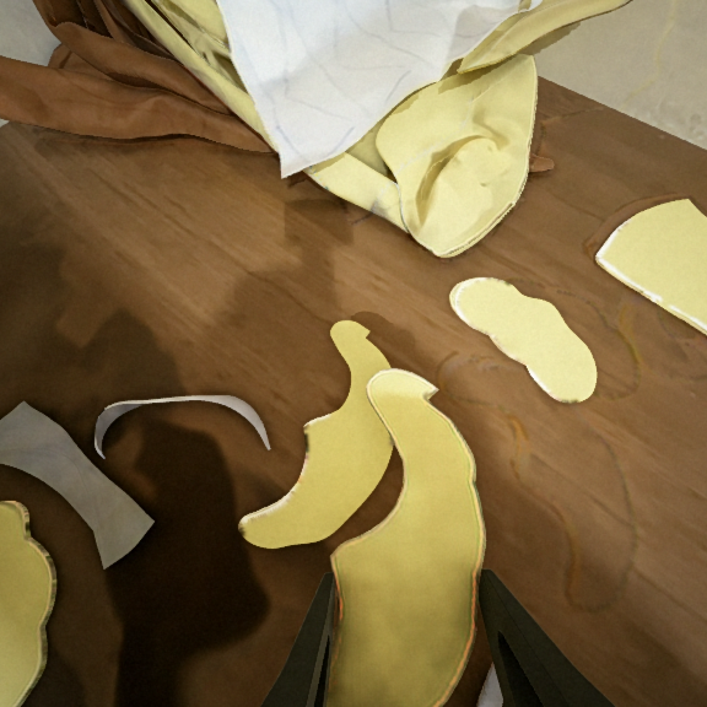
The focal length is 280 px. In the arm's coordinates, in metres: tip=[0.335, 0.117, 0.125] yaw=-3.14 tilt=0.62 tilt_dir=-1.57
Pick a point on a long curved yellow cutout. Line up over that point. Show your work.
Long curved yellow cutout: at (347, 452)
Going straight down, the gripper lands at: (393, 536)
Error right in the picture ≈ -0.025 m
Error up in the picture ≈ 0.043 m
Picture right, in the arm's axes = (cos(yaw), sin(yaw)) = (cos(-3.14), sin(-3.14)) = (-1.000, -0.002)
Picture up, in the arm's axes = (-sin(yaw), cos(yaw)) = (0.002, -1.000)
Move = error right × picture right + error up × picture up = -0.025 × (-1.000, -0.002) + 0.043 × (0.002, -1.000) = (0.025, -0.043) m
Target = tip + move = (0.335, 0.117) + (0.025, -0.043) = (0.360, 0.074) m
Length of the move = √(0.025² + (-0.043)²) = 0.050 m
Lined up to begin with (within 0.02 m)? 0.050 ≥ 0.02, so no
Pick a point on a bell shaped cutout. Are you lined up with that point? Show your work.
Bell shaped cutout: at (706, 286)
Going straight down, the gripper lands at: (393, 536)
Error right in the picture ≈ 0.220 m
Error up in the picture ≈ 0.151 m
Picture right, in the arm's axes = (cos(yaw), sin(yaw)) = (cos(-3.14), sin(-3.14)) = (-1.000, -0.002)
Picture up, in the arm's axes = (-sin(yaw), cos(yaw)) = (0.002, -1.000)
Move = error right × picture right + error up × picture up = 0.220 × (-1.000, -0.002) + 0.151 × (0.002, -1.000) = (-0.220, -0.151) m
Target = tip + move = (0.335, 0.117) + (-0.220, -0.151) = (0.115, -0.034) m
Length of the move = √((-0.220)² + (-0.151)²) = 0.267 m
Lined up (within 0.02 m)? 0.267 ≥ 0.02, so no
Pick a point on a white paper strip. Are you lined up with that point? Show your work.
White paper strip: at (60, 468)
Going straight down, the gripper lands at: (393, 536)
Error right in the picture ≈ -0.183 m
Error up in the picture ≈ 0.034 m
Picture right, in the arm's axes = (cos(yaw), sin(yaw)) = (cos(-3.14), sin(-3.14)) = (-1.000, -0.002)
Picture up, in the arm's axes = (-sin(yaw), cos(yaw)) = (0.002, -1.000)
Move = error right × picture right + error up × picture up = -0.183 × (-1.000, -0.002) + 0.034 × (0.002, -1.000) = (0.183, -0.034) m
Target = tip + move = (0.335, 0.117) + (0.183, -0.034) = (0.518, 0.083) m
Length of the move = √(0.183² + (-0.034)²) = 0.186 m
Lined up (within 0.02 m)? 0.186 ≥ 0.02, so no
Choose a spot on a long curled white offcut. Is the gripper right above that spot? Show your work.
Long curled white offcut: at (235, 404)
Going straight down, the gripper lands at: (393, 536)
Error right in the picture ≈ -0.092 m
Error up in the picture ≈ 0.069 m
Picture right, in the arm's axes = (cos(yaw), sin(yaw)) = (cos(-3.14), sin(-3.14)) = (-1.000, -0.002)
Picture up, in the arm's axes = (-sin(yaw), cos(yaw)) = (0.002, -1.000)
Move = error right × picture right + error up × picture up = -0.092 × (-1.000, -0.002) + 0.069 × (0.002, -1.000) = (0.092, -0.069) m
Target = tip + move = (0.335, 0.117) + (0.092, -0.069) = (0.427, 0.048) m
Length of the move = √(0.092² + (-0.069)²) = 0.115 m
Lined up (within 0.02 m)? 0.115 ≥ 0.02, so no
